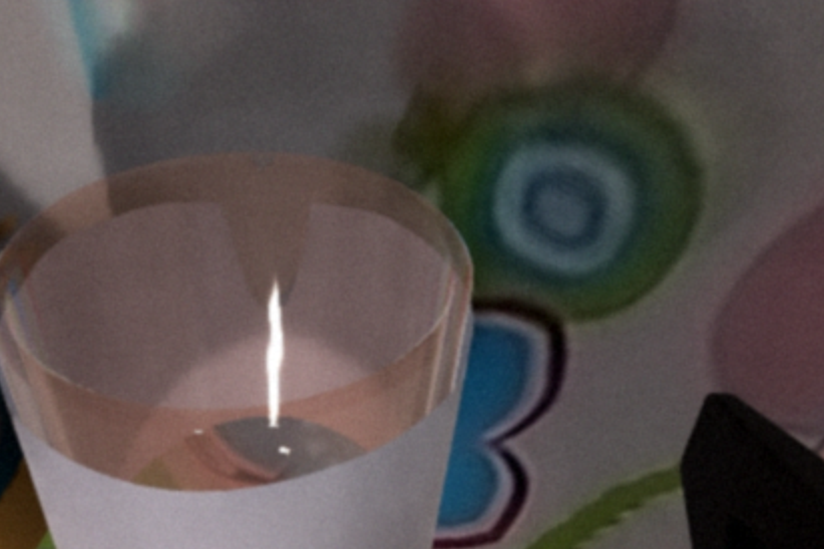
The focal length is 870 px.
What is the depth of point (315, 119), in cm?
15.2
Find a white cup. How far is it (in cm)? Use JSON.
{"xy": [321, 349], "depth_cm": 17.2}
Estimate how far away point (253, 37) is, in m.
0.144
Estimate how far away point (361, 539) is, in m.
0.119
